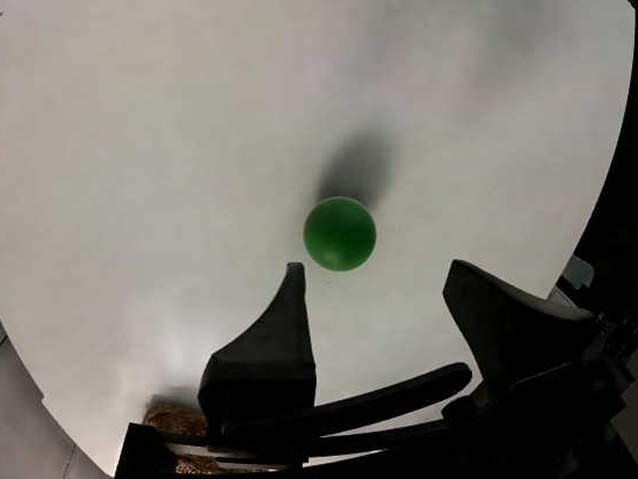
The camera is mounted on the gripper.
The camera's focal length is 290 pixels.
What is the distance that the fingertips are from the green ball @ (340,240)? Give it in cm. A rough figure will do.
3
Up or down, and how much, to bring the fingers in line with point (186,126) in the wrist camera picture? Give it in cm. A rough figure will do. Count up as positive.
6
Lateral offset, tool tip to point (186,126)? Give it in cm. A rough figure will do. Count right as positive.
-10
